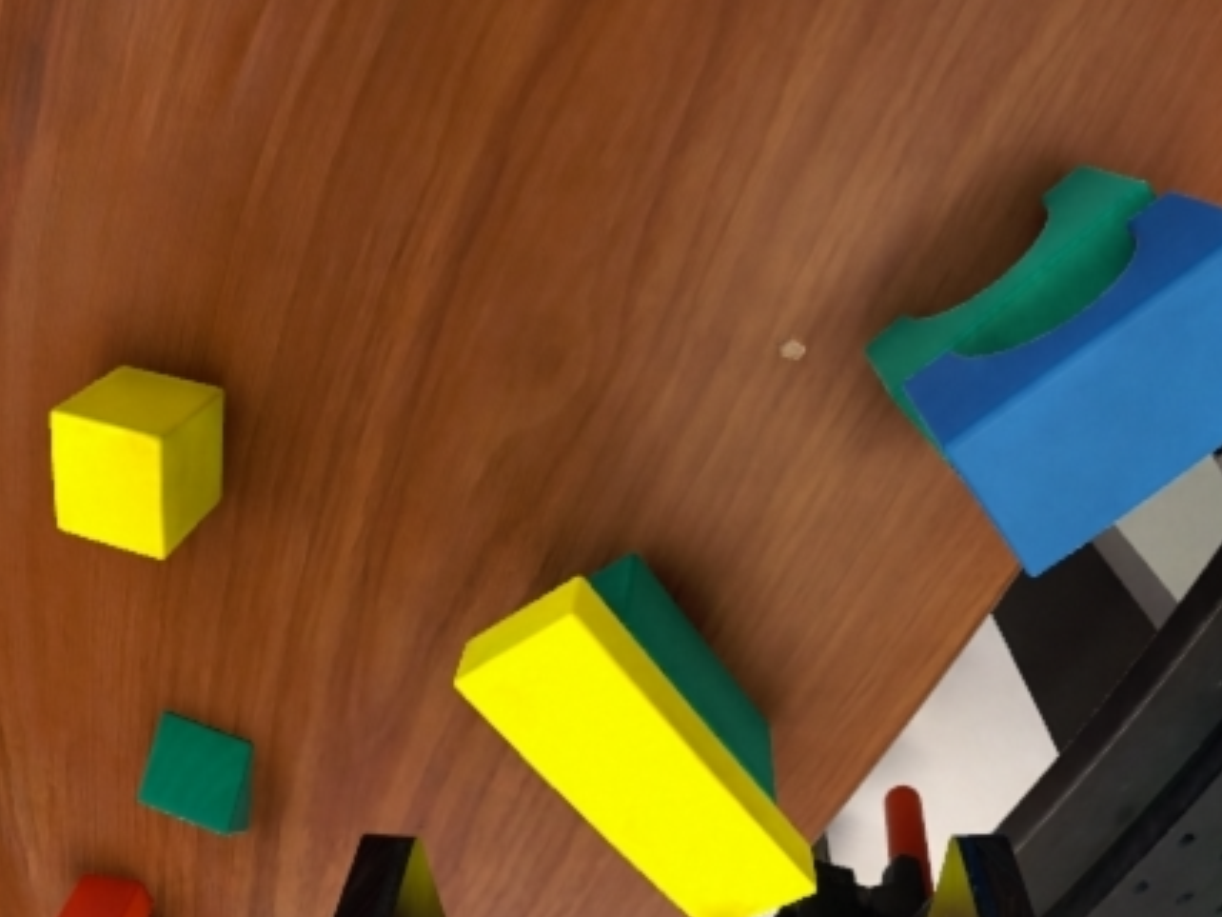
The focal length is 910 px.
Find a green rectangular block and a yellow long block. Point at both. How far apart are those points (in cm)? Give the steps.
Green rectangular block: pixel (658, 627), depth: about 18.8 cm
Yellow long block: pixel (635, 747), depth: about 17.0 cm
Gap in the image plane: about 2.2 cm
Depth gap = 18.8 - 17.0 = 1.8 cm
Distance = sqrt(gap in the image plane^2 + depth gap^2) = sqrt(2.2^2 + 1.8^2) = 2.8 cm
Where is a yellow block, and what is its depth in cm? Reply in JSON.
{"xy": [138, 489], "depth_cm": 15.9}
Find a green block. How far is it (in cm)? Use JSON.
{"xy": [221, 798], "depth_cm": 22.3}
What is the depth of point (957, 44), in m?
0.15
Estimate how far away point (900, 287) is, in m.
0.17
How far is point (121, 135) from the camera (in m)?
0.15
